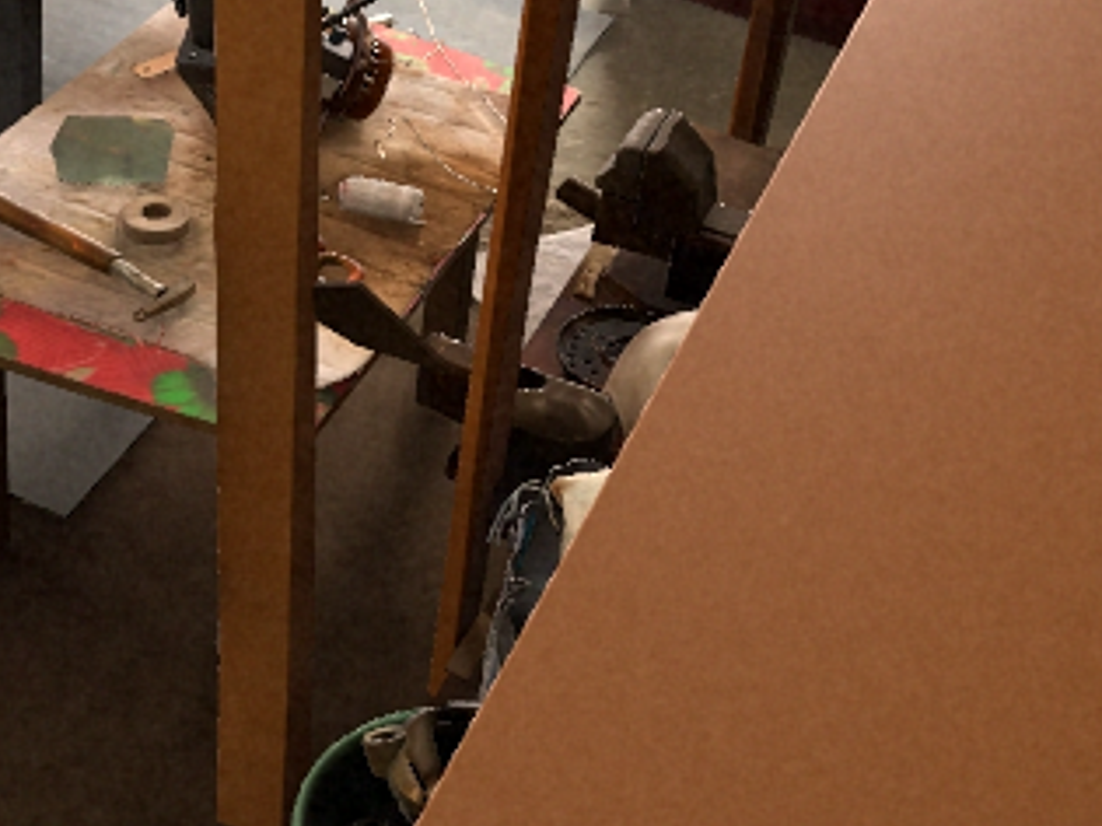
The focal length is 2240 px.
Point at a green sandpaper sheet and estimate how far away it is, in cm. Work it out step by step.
Location: (89, 152)
Edges: (49, 150), (170, 150)
Size in pixels = 170 - 49 = 121 px
Actual size ≈ 10.7 cm
Distance from the camera = focal length · actual size / size in pixels = 2240 · 10.7 / 121 = 198.1 cm
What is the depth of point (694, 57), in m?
3.050
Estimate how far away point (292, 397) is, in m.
1.618
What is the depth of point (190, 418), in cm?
178.9
